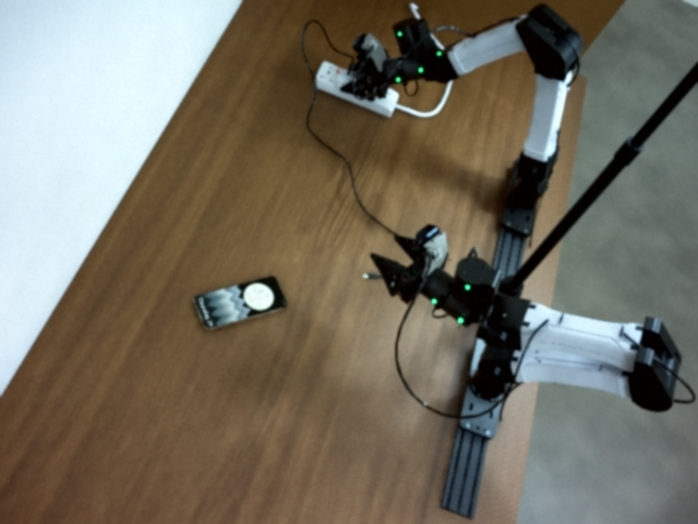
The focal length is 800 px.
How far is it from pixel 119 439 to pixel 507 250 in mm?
884

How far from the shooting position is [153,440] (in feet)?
4.324

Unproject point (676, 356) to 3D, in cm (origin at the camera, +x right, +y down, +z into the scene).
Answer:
(52.4, 15.1, 128.5)

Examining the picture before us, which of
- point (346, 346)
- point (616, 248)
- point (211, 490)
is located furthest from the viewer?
point (616, 248)

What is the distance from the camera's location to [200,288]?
1.489 metres

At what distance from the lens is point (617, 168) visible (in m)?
1.312

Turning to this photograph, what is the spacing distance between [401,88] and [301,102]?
0.263 meters

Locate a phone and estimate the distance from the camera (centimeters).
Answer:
(225,301), 148.0 centimeters

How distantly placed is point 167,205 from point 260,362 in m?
0.370

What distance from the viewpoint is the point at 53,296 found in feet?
4.481

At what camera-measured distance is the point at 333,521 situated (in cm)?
132.7

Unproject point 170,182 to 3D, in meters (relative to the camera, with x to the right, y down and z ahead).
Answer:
(-0.354, -0.157, 1.597)

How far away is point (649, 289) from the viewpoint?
9.284 ft

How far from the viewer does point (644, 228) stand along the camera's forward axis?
2.985 meters

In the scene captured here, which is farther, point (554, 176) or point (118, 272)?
point (554, 176)

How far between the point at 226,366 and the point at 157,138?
521 mm

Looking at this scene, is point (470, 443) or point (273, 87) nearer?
point (470, 443)

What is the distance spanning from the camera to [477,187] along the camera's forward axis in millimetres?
1815
